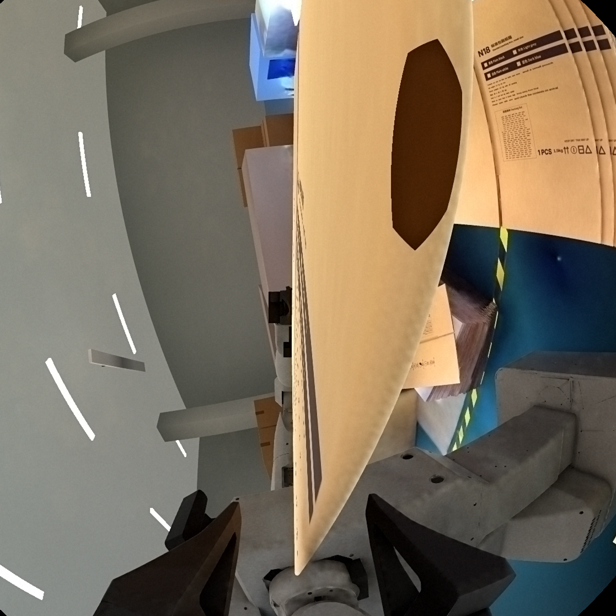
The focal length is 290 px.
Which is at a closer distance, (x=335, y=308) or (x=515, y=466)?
(x=335, y=308)

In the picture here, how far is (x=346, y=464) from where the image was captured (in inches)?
1.29

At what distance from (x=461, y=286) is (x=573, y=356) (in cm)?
63.4

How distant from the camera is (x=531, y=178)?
1.096 ft

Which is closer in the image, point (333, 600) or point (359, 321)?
point (359, 321)

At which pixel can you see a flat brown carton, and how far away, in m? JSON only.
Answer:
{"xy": [388, 220], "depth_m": 0.017}

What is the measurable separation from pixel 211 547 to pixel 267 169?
3.598 feet

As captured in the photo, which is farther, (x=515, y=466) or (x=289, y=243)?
(x=289, y=243)

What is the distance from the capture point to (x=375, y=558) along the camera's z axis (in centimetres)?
8.9

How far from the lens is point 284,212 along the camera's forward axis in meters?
1.059

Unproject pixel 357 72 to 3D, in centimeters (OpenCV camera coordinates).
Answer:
(0.5, -2.0, 1.9)

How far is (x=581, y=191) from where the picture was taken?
0.252 metres

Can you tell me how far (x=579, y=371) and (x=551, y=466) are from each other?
24.5 centimetres

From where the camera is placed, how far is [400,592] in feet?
0.228

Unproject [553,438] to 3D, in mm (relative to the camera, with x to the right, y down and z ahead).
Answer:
(573, 300, 455)

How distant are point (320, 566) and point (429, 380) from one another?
0.960 metres

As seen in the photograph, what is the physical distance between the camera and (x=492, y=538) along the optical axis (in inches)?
18.16

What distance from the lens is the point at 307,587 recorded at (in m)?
0.297
